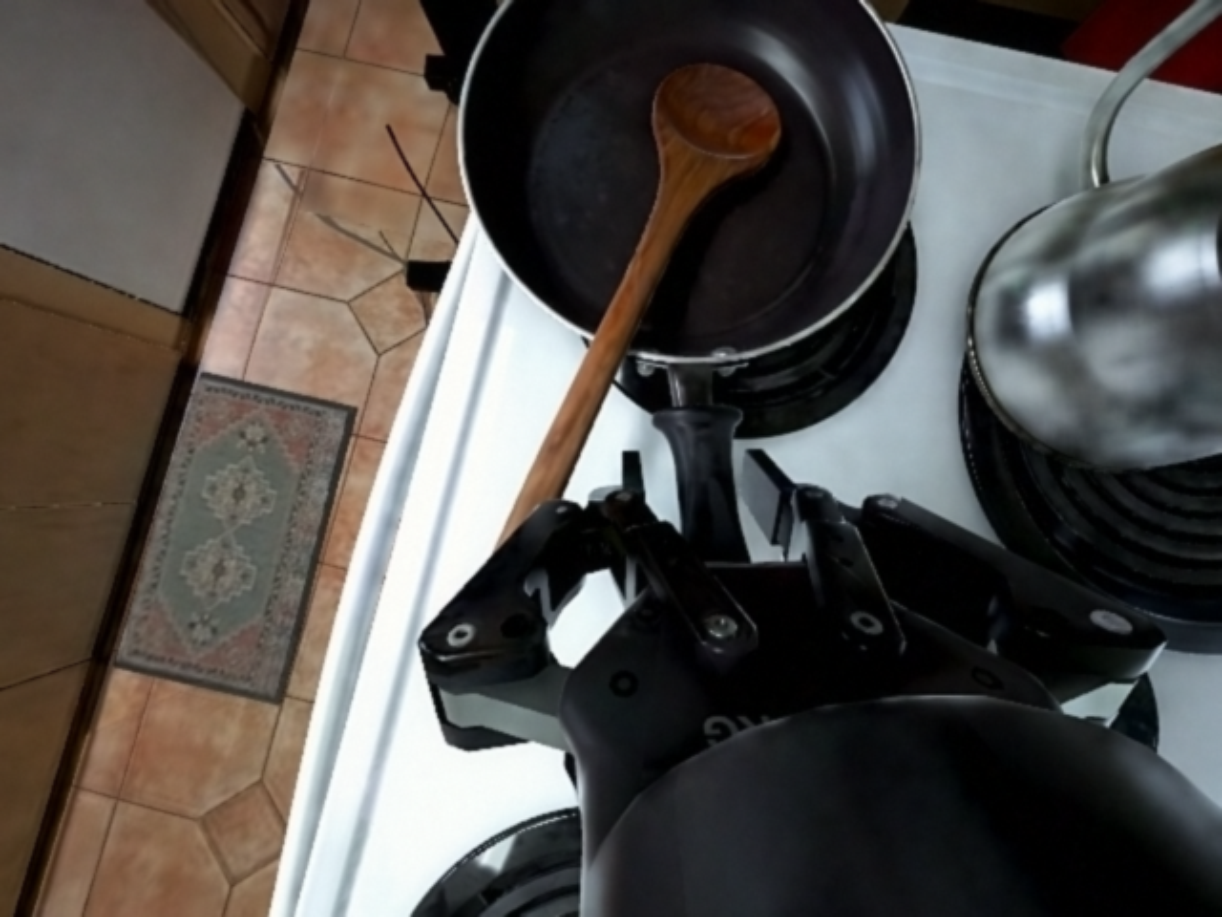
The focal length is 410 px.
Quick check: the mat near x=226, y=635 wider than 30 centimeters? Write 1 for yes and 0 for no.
1

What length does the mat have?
approx. 81.7 centimeters

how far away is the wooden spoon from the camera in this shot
approx. 19.0 centimeters

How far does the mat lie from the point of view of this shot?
approx. 109.0 centimeters

